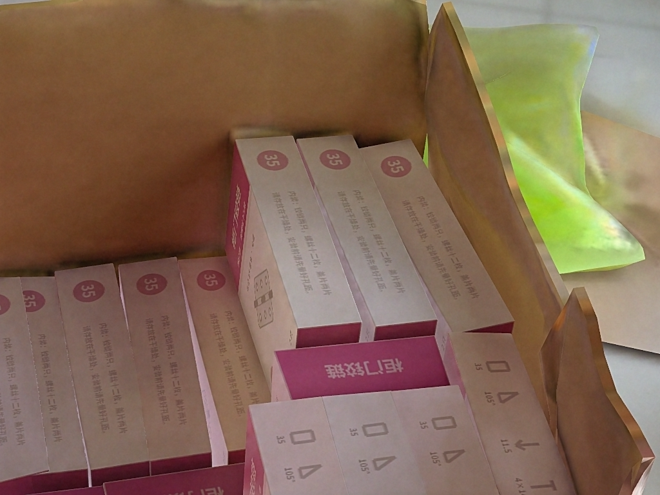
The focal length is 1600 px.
The distance from the camera to the surface at (x=593, y=142) is 46.5 inches.
The surface at (x=278, y=281) sits 25.9 inches from the camera.
A straight line from the surface at (x=646, y=194) to the surface at (x=470, y=315) would be 20.6 inches long.
